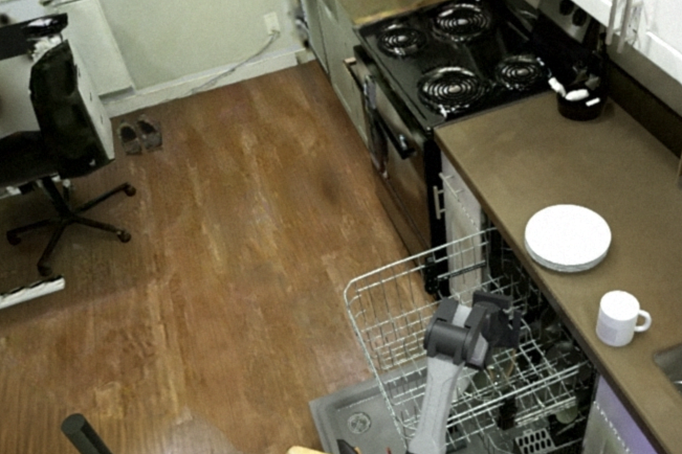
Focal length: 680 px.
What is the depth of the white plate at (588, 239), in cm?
163.2
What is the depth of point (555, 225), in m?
1.729
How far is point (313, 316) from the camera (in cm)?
281.0
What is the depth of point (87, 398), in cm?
264.6
